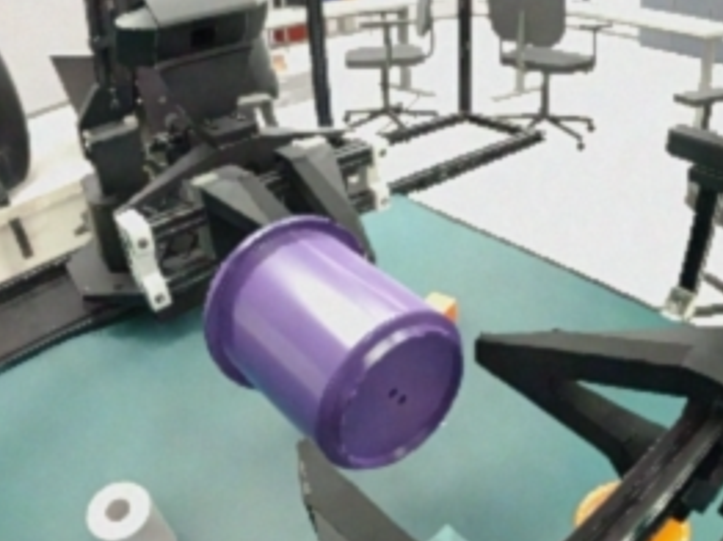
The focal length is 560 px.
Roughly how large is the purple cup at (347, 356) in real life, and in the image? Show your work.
Physical size ≈ 9.6 cm
Edge pixels: (229, 254), (435, 432)
Size in pixels = √((435 - 229)² + (432 - 254)²) = 272 px
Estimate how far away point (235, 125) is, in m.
0.280
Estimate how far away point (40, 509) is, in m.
0.310
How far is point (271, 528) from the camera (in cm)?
32.2
